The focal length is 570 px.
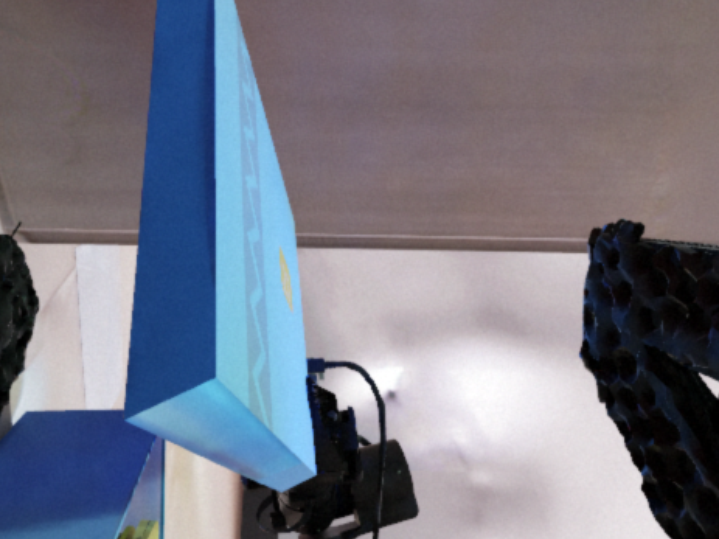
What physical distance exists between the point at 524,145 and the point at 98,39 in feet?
1.35

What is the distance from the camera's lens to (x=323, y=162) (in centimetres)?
55.8

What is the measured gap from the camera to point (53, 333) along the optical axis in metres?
0.71

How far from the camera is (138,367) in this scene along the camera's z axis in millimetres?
163

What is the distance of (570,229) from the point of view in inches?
25.58

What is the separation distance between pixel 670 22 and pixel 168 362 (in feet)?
1.74

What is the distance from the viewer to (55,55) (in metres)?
0.45

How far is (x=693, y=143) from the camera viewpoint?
0.60 meters

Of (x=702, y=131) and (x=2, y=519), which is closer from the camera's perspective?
(x=2, y=519)

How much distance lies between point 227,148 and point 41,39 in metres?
0.35

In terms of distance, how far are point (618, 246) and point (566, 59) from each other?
0.50m

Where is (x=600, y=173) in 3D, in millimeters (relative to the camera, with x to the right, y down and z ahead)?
(240, -100, 606)

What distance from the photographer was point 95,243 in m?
0.59

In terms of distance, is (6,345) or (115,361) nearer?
(6,345)

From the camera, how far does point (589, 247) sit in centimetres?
8.5

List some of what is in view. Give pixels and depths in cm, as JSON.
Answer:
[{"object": "light blue shoebox lid", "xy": [250, 392], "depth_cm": 21.1}]

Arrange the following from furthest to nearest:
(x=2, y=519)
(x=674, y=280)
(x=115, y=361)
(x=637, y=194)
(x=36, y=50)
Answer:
(x=115, y=361)
(x=637, y=194)
(x=36, y=50)
(x=2, y=519)
(x=674, y=280)

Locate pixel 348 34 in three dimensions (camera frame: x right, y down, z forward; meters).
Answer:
(-0.011, -0.204, 0.479)
